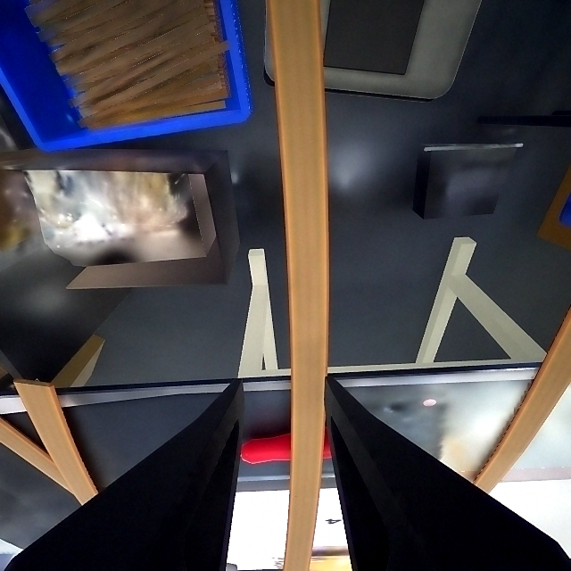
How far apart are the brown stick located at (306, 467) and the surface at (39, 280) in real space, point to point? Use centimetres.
About 96.4cm.

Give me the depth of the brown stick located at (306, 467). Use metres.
About 0.154m.

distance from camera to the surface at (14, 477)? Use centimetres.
About 20.1cm.

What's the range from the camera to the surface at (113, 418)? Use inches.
About 6.2in.

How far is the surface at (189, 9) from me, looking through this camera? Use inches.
About 26.0in.

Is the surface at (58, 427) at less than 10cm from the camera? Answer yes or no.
No.

